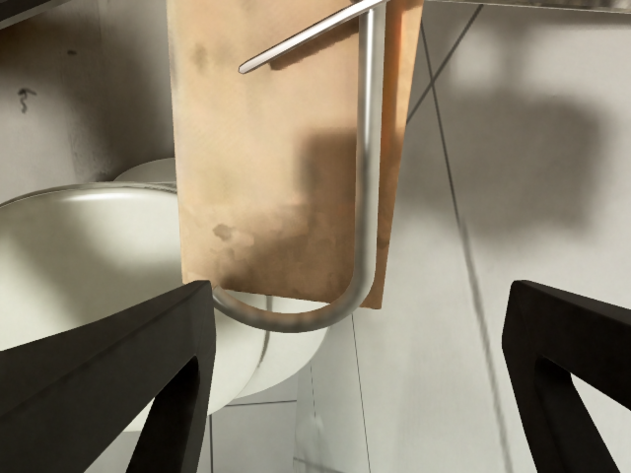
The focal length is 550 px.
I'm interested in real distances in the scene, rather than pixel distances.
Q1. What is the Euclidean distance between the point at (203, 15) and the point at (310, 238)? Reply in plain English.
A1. distance from the point at (203, 15) to the point at (310, 238) is roughly 7.3 cm

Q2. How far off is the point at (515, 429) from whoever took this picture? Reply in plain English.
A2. Judging by eye, the point at (515, 429) is 40.7 cm from the camera.

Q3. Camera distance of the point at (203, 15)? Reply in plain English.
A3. The point at (203, 15) sits 14.3 cm from the camera.

